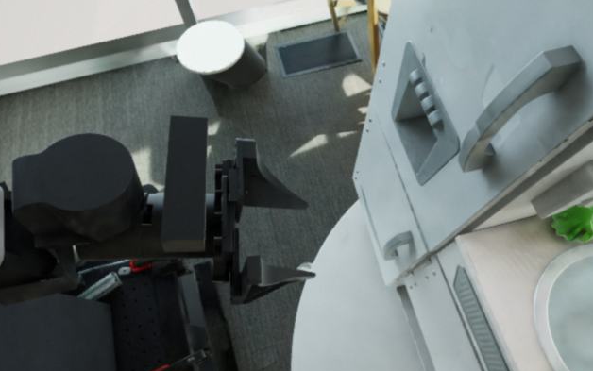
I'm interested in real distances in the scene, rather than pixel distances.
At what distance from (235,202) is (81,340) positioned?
0.519m

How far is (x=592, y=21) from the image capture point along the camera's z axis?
17.9 centimetres

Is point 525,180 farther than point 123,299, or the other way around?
point 123,299

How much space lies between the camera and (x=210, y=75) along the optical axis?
1.377 m

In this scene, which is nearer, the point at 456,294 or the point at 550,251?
the point at 550,251

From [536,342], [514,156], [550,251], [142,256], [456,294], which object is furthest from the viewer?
[456,294]

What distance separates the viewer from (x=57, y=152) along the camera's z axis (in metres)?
0.226

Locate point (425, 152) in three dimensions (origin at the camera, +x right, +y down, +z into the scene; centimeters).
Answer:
(16.2, -4.1, 45.4)

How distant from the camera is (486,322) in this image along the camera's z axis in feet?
1.199

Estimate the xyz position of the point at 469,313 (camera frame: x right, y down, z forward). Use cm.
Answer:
(19.2, 14.2, 40.0)

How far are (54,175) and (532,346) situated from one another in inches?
16.09

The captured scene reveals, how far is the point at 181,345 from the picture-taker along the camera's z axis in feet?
2.358

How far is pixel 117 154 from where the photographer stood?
0.770 ft

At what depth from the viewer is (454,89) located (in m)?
0.317

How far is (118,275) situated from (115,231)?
59.3cm

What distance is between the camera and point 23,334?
489mm

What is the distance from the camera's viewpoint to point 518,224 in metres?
0.376

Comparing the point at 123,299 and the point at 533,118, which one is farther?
the point at 123,299

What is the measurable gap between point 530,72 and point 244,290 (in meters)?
0.238

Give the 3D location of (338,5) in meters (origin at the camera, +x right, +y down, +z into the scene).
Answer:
(0.177, -0.760, 1.525)

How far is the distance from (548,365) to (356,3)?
1.625m

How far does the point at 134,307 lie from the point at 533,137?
755 millimetres

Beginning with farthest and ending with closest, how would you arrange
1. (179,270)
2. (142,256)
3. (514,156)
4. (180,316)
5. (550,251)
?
(179,270)
(180,316)
(550,251)
(142,256)
(514,156)
